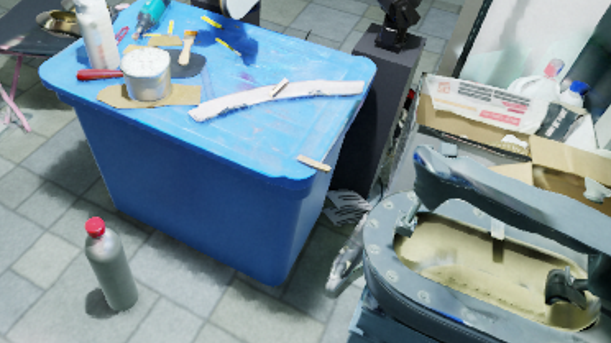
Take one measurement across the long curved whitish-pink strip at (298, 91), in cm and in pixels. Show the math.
Real size ≈ 37.1 cm
Edges: (187, 111), (364, 80)
Size in the image = √((364 − 187)² + (111 − 80)²) = 180 px
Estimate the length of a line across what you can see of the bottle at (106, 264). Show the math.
Real size ≈ 7.3 cm
Edges: (93, 270), (126, 256)
Size in the image = √((126 − 93)² + (270 − 256)²) = 36 px
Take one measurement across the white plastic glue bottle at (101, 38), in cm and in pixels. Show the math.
Real size ≈ 6.3 cm
Edges: (83, 43), (114, 36)
Size in the image = √((114 − 83)² + (43 − 36)²) = 32 px
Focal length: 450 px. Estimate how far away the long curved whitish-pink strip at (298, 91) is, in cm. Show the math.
Distance = focal length × real size ÷ size in the image = 450 × 37.1 ÷ 180 = 92.8 cm
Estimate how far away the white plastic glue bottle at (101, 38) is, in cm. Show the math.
Distance = focal length × real size ÷ size in the image = 450 × 6.3 ÷ 32 = 88.6 cm
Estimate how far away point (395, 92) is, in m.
1.066
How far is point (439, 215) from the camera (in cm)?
86.0
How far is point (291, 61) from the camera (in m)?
1.007
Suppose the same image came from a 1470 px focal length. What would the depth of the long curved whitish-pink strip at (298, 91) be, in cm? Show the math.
Distance = focal length × real size ÷ size in the image = 1470 × 37.1 ÷ 180 = 303.0 cm
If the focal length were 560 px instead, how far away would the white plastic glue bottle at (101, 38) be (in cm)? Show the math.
Distance = focal length × real size ÷ size in the image = 560 × 6.3 ÷ 32 = 110.2 cm
